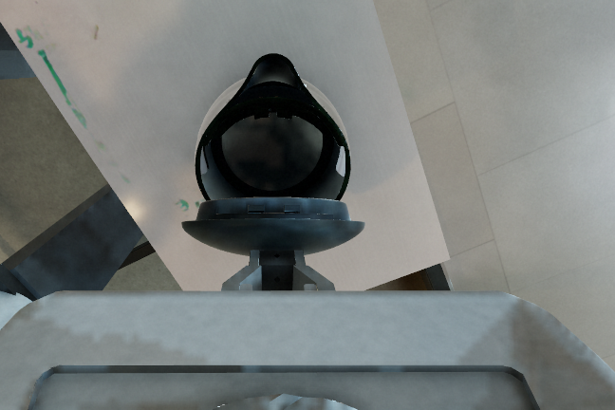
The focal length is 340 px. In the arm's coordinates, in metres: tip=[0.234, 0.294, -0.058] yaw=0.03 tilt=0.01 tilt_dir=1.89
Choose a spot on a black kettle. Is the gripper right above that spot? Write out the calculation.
Black kettle: pixel (260, 172)
Where the gripper would land: (276, 253)
Error right in the image ≈ -0.017 m
Error up in the image ≈ -0.028 m, after correcting for the viewing angle (in raw pixels, the point is above the landing spot)
Image right, in the arm's axes = (cos(yaw), sin(yaw)) = (cos(0.03), sin(0.03)) = (1.000, 0.030)
Image up, in the arm's axes = (-sin(yaw), cos(yaw)) = (-0.030, 1.000)
Move = error right × image right + error up × image up = -0.017 × (1.000, 0.030) + (-0.028) × (-0.030, 1.000) = (-0.016, -0.029) m
Goal = tip + move = (0.234, 0.294) + (-0.016, -0.029) = (0.218, 0.265) m
Length of the move = √((-0.016)² + (-0.029)²) = 0.033 m
Lined up (within 0.02 m)? 0.033 ≥ 0.02, so no
